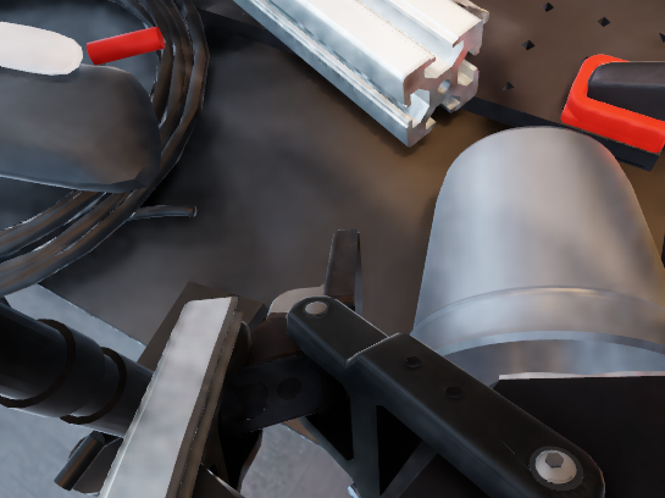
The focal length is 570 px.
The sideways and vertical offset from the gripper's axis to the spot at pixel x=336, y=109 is 5.8 cm to the left and 1.6 cm up.
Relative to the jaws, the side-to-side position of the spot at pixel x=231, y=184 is 10.0 cm to the left.
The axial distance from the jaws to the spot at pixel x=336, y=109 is 9.2 cm.
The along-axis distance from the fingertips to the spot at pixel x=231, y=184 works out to 6.5 cm.
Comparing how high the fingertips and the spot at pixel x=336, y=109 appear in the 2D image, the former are lower.
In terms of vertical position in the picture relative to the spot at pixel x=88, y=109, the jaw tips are further down.
